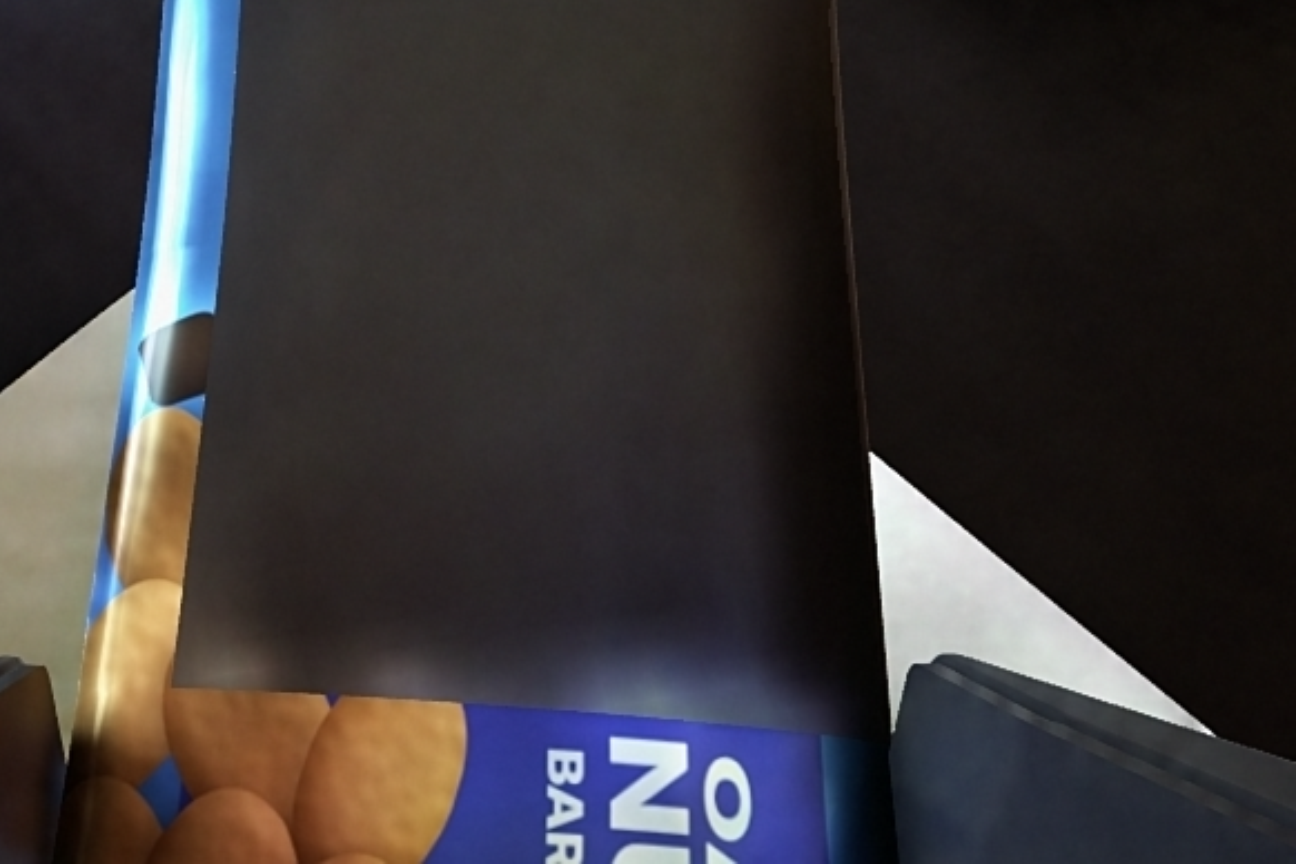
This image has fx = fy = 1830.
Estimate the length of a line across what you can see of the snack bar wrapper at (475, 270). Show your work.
Real size ≈ 4.3 cm
Edges: (138, 270), (854, 270)
Apparent size = 854 − 138 = 716 px
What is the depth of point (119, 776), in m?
0.094
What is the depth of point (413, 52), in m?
0.115
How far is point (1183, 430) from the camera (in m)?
0.179
